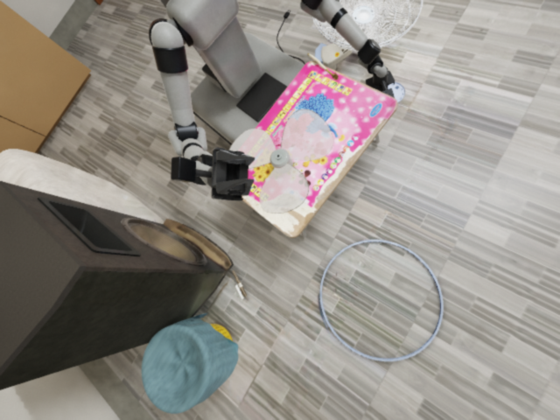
1. I want the one farther from the camera, the white wire fan guard near (x=361, y=22) or pixel (x=481, y=325).
The white wire fan guard near (x=361, y=22).
2. depth of pixel (x=49, y=40)
About 157 centimetres.
3. Give me the direct distance from pixel (x=316, y=67) to the white wire fan guard near (x=361, y=22).
About 36 centimetres.
4. Estimate depth: pixel (x=418, y=258).
About 100 centimetres.
5. Please tell me the depth of pixel (x=316, y=67) as seen from the camera.
About 101 centimetres.
6. How far would I have to move to get from pixel (x=526, y=380) to pixel (x=8, y=39) in a straight line?
About 278 centimetres.
